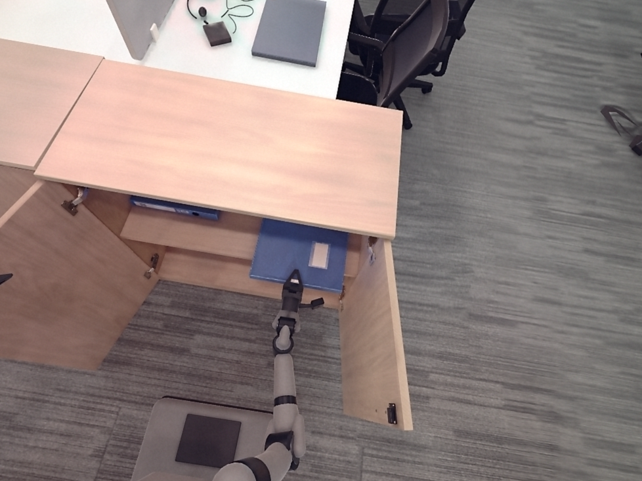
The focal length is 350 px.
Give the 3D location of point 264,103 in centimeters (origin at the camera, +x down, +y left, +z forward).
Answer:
(-39.0, 16.2, 98.8)

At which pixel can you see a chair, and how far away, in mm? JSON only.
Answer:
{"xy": [431, 22], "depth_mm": 1301}

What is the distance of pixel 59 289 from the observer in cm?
103.9

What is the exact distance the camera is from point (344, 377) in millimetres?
1402

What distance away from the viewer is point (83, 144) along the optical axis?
2.877 ft

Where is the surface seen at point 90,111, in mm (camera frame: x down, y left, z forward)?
(-348, 619, 922)

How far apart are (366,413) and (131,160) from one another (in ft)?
3.11

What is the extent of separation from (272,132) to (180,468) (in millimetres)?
1163

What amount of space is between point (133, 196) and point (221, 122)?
0.52 meters

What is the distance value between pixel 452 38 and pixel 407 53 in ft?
1.89

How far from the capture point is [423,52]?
49.05 inches

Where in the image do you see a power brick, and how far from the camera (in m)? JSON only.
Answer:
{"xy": [216, 33], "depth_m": 1.271}

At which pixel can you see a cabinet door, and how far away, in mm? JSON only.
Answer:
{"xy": [379, 357], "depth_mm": 891}

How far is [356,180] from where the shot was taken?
2.975 feet

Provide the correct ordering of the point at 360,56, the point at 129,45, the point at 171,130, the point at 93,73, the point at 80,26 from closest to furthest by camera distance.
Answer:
the point at 171,130
the point at 93,73
the point at 129,45
the point at 80,26
the point at 360,56

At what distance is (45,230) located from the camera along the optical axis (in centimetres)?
90.7

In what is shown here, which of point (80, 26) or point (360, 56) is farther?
point (360, 56)

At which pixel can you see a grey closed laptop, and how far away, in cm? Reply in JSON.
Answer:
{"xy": [291, 23], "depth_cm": 133.2}

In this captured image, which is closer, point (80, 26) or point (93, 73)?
point (93, 73)

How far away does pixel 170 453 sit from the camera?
1204 mm

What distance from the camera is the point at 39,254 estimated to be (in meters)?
0.92
